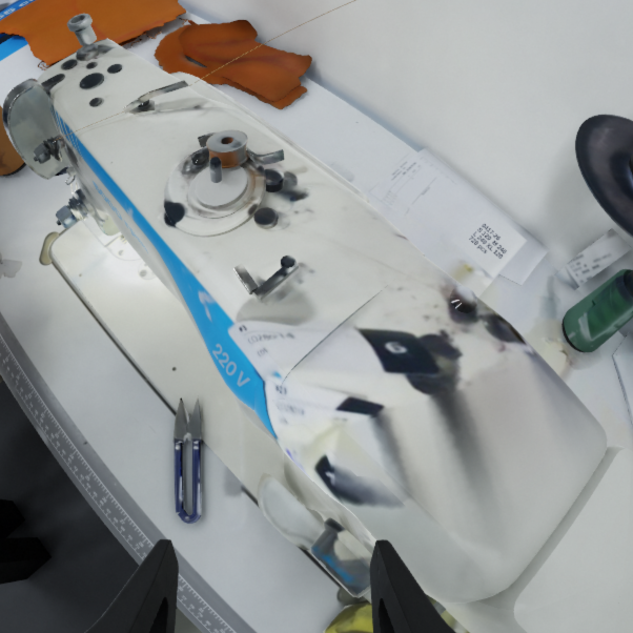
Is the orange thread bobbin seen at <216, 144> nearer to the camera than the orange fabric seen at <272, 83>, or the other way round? the orange thread bobbin
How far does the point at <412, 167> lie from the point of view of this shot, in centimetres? 52.6 cm
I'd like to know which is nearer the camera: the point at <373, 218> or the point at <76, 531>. the point at <373, 218>
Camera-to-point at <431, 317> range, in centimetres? 20.7 cm
